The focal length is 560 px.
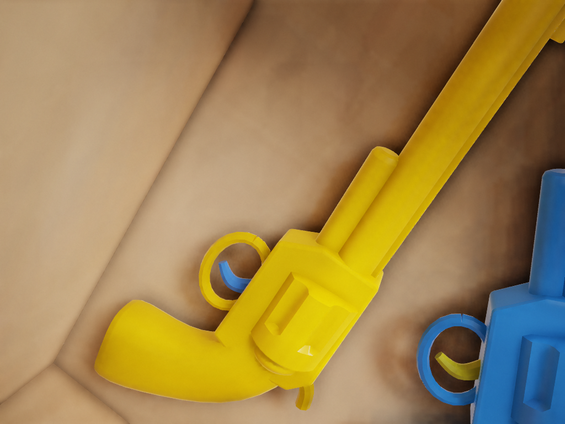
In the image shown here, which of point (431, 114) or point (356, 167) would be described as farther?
point (356, 167)

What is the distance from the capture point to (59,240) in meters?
0.17

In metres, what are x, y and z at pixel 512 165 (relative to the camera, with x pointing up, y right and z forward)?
(0.014, 0.072, 0.174)

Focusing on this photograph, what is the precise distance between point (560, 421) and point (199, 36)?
0.15 m

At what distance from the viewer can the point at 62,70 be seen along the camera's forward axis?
0.12 m

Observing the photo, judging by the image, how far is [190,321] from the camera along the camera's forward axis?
0.23 meters

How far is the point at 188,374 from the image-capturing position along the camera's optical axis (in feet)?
0.68

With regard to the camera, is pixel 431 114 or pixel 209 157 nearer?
pixel 431 114

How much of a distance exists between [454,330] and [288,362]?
6.0 centimetres

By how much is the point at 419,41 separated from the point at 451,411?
0.13 meters

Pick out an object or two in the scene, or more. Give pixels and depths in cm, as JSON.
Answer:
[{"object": "yellow toy gun", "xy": [240, 362], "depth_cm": 20.0}]

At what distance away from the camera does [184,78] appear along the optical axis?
0.17 m

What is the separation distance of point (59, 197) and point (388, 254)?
9.9cm

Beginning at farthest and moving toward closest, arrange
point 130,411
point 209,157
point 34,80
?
point 130,411, point 209,157, point 34,80

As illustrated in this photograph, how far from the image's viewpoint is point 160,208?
217mm

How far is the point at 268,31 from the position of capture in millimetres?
185

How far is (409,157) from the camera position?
0.531 ft

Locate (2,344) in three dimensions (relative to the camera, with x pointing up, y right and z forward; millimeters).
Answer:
(-45, -95, 189)
